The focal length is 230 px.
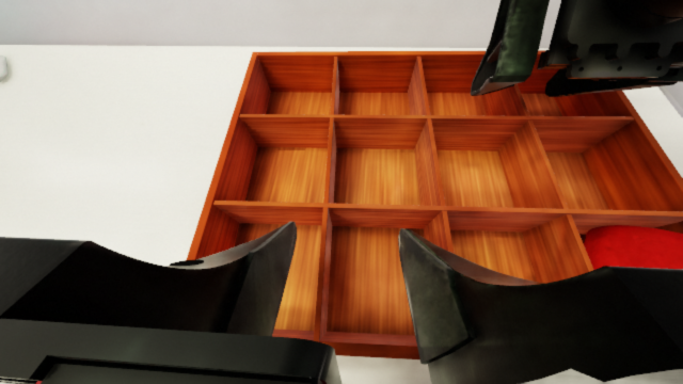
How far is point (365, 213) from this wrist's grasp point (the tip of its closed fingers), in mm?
33

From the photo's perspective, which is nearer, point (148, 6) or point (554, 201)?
point (554, 201)

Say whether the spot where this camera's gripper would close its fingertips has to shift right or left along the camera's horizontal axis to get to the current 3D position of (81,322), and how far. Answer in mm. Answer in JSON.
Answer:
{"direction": "left", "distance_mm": 44}

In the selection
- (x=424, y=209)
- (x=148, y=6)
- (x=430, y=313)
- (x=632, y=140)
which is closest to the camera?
(x=430, y=313)

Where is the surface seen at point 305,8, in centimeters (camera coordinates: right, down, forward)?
(-4.6, -23.5, 29.2)

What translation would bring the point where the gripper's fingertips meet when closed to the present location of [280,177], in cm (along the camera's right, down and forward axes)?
(-6.5, -3.5, 8.7)

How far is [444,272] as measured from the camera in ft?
0.264

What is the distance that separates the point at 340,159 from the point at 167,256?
0.181m

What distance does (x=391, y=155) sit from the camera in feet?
0.778

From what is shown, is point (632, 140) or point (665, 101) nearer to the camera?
point (632, 140)

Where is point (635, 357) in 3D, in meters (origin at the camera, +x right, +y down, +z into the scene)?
(0.037, 0.021, 0.029)

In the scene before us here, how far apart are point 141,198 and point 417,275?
0.263 m

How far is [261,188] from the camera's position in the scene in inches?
8.83

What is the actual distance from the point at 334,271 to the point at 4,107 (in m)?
0.459

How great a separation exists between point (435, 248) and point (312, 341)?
0.090 metres

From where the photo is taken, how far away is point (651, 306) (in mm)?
28

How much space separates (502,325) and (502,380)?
1.3cm

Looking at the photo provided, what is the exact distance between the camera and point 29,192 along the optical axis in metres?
0.232

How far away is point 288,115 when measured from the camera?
20.2 cm

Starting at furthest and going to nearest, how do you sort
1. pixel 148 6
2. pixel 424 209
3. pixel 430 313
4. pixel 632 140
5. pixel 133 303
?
pixel 148 6
pixel 632 140
pixel 424 209
pixel 430 313
pixel 133 303

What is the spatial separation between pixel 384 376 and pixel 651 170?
25.7 cm

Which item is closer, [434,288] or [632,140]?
[434,288]

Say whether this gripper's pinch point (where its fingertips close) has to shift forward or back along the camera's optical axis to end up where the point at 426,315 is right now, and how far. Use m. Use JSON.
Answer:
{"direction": "back", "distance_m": 0.044}

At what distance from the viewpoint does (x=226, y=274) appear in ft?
0.250

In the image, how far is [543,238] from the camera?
0.574 feet

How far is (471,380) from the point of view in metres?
0.068

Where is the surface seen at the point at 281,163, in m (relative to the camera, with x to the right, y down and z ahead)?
(-0.062, -0.029, 0.236)
